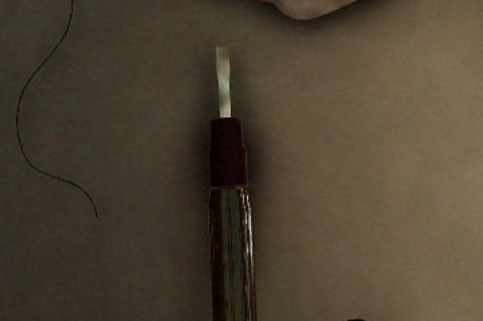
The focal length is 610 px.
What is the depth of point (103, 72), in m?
0.186
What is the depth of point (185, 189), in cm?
18.2
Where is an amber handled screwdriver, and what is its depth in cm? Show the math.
Location: (221, 161)
Opposite edges: (209, 200), (249, 198)
Size in the image = sqrt((249 - 209)^2 + (200 - 198)^2) = 40 px
True size: about 1.1 cm
Depth = focal length * true size / size in the image = 610 * 1.1 / 40 = 16.8 cm
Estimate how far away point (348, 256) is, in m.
0.179
